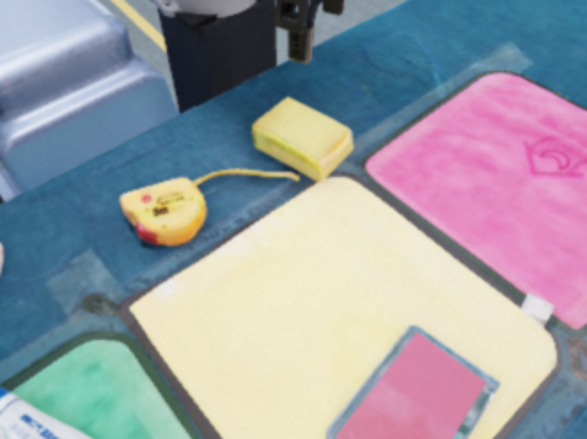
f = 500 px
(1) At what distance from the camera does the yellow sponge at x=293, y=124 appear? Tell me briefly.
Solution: It's roughly 569 millimeters from the lens.
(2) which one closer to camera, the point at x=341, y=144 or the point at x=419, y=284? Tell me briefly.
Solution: I'd say the point at x=419, y=284.
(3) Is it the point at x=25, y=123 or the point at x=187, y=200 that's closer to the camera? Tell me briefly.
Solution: Should be the point at x=187, y=200.
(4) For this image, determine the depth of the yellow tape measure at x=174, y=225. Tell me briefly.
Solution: It's roughly 487 millimeters from the lens.
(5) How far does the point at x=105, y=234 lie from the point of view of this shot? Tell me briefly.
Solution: 513 millimeters or so.
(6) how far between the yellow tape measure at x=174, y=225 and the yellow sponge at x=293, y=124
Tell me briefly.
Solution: Around 182 millimeters.
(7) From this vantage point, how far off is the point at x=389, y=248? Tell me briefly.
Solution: About 502 millimeters from the camera.
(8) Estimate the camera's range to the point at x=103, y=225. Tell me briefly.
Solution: Its depth is about 520 millimeters.
